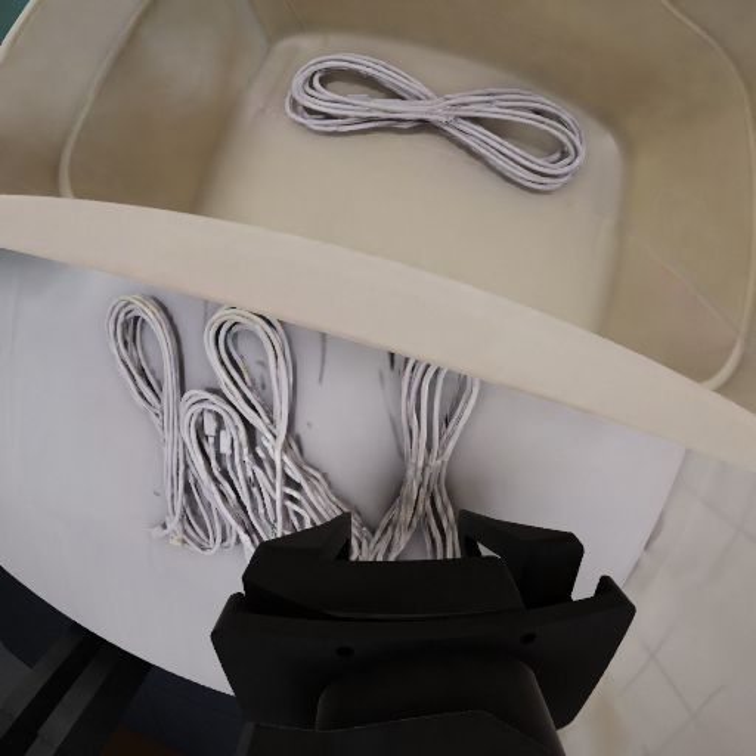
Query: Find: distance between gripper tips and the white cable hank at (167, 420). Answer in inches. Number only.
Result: 6.4
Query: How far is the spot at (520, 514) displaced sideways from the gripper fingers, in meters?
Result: right: 0.087
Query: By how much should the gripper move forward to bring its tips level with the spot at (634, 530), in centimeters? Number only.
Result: 6.0
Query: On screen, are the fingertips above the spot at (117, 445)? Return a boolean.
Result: False
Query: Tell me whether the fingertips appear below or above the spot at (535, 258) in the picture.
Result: Below
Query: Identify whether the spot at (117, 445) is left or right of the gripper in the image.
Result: left
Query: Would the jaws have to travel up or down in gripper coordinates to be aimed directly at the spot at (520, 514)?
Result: down
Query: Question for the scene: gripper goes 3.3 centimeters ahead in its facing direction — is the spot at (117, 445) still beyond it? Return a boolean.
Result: True
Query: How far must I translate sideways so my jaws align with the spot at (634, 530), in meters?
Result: right: 0.199
